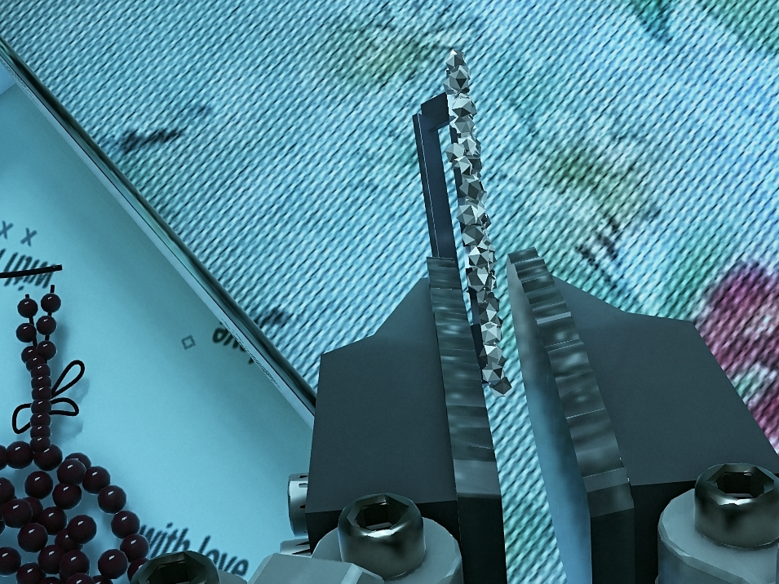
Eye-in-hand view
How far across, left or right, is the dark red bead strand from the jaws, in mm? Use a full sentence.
For the fingers to line up with the dark red bead strand, the hand should shift 70 mm to the left.
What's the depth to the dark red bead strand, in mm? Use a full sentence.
Seen from the camera, the dark red bead strand lies at a depth of 206 mm.
